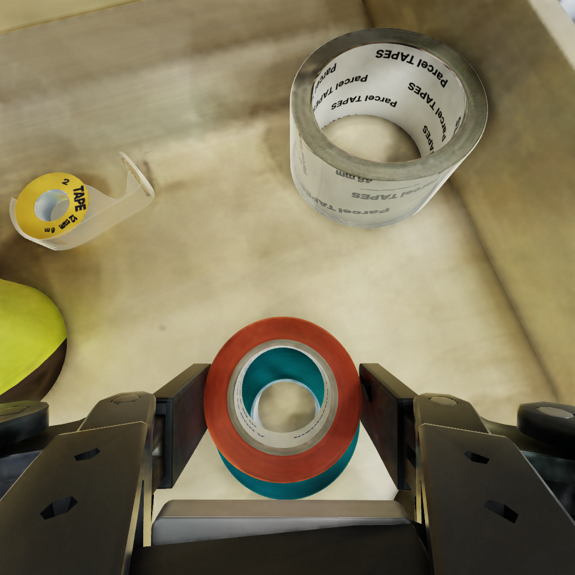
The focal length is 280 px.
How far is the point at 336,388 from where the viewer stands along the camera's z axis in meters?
0.093

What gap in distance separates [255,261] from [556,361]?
17.7cm

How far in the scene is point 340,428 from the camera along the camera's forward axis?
9.0 centimetres

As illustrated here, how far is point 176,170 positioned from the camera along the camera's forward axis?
0.191 m

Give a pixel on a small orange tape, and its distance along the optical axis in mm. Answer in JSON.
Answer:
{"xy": [235, 428], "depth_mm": 90}

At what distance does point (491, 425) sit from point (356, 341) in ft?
0.341

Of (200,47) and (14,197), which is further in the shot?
(200,47)

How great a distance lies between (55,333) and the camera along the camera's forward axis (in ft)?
0.519

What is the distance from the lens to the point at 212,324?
0.168 meters

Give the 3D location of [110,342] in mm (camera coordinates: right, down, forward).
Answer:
(-105, 33, 166)

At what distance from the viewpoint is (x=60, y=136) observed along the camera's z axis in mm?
198

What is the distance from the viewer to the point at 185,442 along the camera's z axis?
0.075 m

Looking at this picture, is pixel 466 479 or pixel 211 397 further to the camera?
pixel 211 397

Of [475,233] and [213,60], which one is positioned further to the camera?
[213,60]

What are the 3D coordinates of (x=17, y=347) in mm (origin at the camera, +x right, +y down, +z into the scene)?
(-131, 29, 135)

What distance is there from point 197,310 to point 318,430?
10.7 cm

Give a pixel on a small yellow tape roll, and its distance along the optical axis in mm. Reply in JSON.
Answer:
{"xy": [70, 202], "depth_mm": 171}

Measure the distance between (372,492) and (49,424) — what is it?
18.1 cm

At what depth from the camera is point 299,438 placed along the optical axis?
95 mm

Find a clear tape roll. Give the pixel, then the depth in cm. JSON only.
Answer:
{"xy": [408, 72], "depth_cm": 16.3}
